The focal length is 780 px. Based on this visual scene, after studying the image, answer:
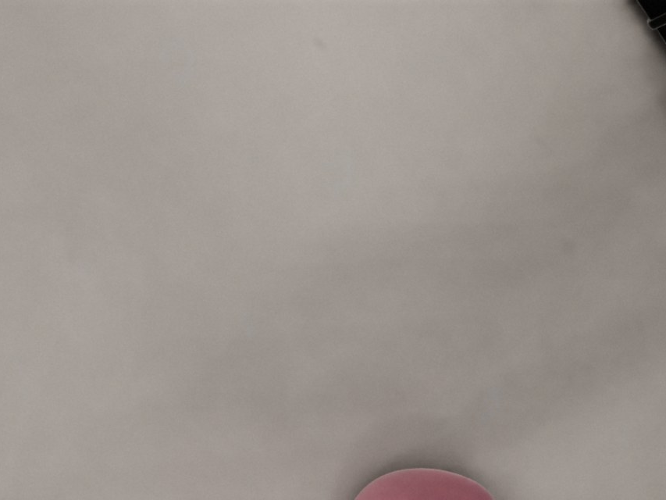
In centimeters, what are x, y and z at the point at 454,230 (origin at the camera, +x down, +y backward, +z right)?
(-0.7, -28.2, 4.4)

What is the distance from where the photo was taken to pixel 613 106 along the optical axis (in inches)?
12.05

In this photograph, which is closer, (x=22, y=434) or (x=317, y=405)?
(x=22, y=434)

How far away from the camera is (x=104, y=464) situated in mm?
241

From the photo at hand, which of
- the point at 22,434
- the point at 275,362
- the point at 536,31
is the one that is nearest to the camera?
the point at 22,434

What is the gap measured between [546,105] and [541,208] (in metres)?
0.039

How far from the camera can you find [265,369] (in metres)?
0.258

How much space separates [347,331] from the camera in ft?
0.879

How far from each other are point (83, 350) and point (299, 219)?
8.2 cm

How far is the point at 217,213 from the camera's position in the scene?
0.257 metres

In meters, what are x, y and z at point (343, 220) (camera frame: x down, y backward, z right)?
(-0.010, -0.270, 0.003)

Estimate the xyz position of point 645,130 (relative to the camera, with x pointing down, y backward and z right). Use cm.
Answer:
(-4.7, -31.0, 12.3)

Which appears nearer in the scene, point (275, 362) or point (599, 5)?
point (275, 362)

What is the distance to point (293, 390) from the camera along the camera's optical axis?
26.1cm

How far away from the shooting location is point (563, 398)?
0.955 feet

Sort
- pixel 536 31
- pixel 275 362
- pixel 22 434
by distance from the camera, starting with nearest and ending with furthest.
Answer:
pixel 22 434
pixel 275 362
pixel 536 31

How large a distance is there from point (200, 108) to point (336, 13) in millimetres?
60

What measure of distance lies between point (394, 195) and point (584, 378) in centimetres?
10.0

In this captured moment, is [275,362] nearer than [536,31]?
Yes

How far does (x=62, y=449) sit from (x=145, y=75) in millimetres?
122

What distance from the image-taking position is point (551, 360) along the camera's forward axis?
0.291 m

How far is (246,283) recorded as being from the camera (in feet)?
0.847

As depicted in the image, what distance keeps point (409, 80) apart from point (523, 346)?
0.105m
